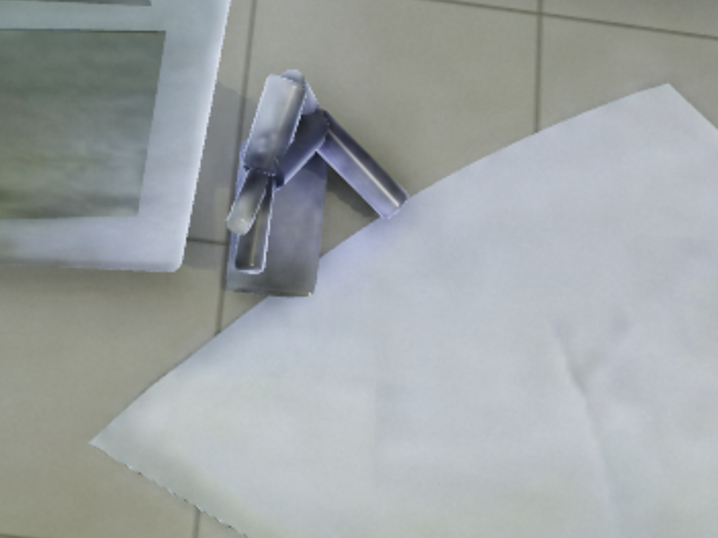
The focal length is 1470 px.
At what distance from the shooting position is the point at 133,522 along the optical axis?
47.5 centimetres

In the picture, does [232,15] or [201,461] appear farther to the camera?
[232,15]

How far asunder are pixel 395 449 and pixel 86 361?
107 millimetres

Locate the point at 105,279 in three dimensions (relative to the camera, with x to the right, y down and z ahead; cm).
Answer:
(-8.7, 0.4, 50.0)

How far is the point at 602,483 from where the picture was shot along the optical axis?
489 millimetres

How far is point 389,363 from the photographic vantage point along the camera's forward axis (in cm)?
49.9

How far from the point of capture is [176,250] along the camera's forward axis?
1.521 ft

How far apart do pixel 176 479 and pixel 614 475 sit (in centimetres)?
14.3

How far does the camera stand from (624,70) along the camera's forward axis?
563mm

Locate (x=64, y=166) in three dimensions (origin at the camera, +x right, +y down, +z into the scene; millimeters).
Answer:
(-81, -28, 397)

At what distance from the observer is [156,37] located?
0.33 metres

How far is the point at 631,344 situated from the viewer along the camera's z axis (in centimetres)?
51.3

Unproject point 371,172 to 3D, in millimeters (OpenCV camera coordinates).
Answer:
(4, -33, 508)

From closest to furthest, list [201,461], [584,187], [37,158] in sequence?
[37,158] → [201,461] → [584,187]

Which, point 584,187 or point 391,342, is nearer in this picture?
point 391,342

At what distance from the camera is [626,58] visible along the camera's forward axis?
565 millimetres

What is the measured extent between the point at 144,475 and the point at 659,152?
223 mm

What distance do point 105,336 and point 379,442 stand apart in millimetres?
99

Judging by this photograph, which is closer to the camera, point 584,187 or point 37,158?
point 37,158

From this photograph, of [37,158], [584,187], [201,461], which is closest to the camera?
[37,158]

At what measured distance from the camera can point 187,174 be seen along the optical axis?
0.41 metres

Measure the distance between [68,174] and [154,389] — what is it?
109mm

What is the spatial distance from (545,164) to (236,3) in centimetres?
12.9
